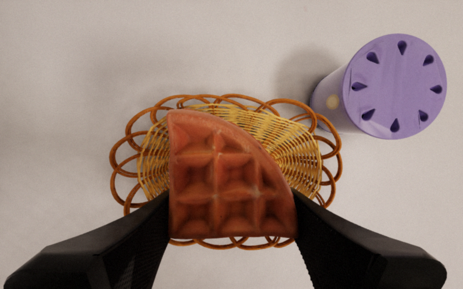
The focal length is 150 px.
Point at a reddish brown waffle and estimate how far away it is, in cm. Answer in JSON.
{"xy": [238, 171], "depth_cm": 9.5}
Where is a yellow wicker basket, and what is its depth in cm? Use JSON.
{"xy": [249, 122], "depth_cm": 13.7}
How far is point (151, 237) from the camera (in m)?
0.072
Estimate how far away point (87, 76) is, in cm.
15.2
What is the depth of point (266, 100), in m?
0.159
